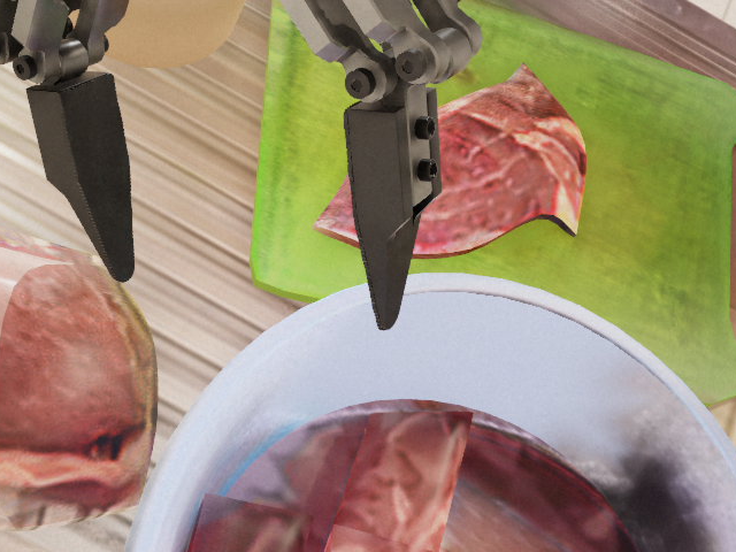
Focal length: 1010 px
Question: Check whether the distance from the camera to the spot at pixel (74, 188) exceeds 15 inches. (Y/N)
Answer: N

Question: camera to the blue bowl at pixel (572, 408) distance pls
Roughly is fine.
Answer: 16 inches

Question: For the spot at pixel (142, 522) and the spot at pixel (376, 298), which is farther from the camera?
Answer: The spot at pixel (142, 522)

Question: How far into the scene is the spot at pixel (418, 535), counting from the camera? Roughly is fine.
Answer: 15 inches

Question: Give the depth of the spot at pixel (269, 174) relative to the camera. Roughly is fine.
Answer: 18 inches

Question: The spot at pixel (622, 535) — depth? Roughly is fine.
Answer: 17 inches

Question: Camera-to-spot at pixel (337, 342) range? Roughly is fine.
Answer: 14 inches

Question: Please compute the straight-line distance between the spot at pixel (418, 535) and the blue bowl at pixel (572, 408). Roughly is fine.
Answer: 3 inches

